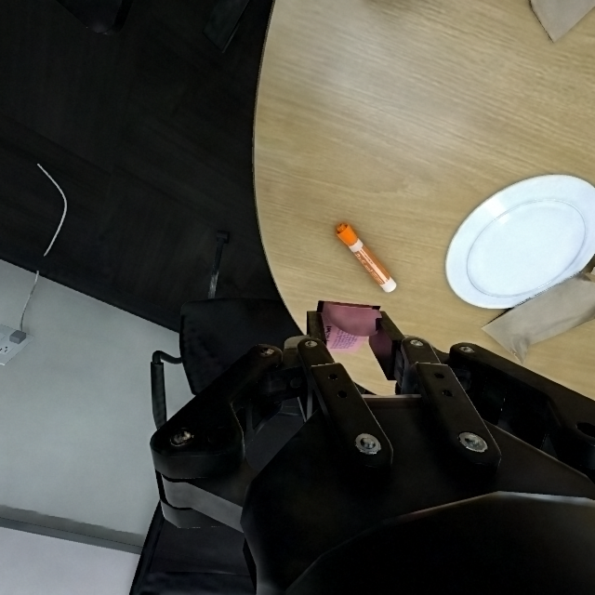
How much further from the lens than the white plate at (515,230) is the spot at pixel (74,356)?
[a] 25.3 cm [b] 41.3 cm [c] 67.3 cm
c
Can you tell if the spot at pixel (284,244) is closer to the camera than the pink sweetener packet at (344,326)?
[a] Yes [b] No
b
For this image, determine the depth of the orange marker at (365,258).
[a] 185.4 cm [b] 39.0 cm [c] 17.9 cm [d] 85.0 cm
b
Tell me the distance from the camera to the grey-beige napkin at (525,326).
[a] 87.8 cm [b] 319.9 cm [c] 46.0 cm [d] 167.6 cm
c
Is the spot at pixel (41,66) nearer than 60 cm to the camera or not?
[a] No [b] Yes
a
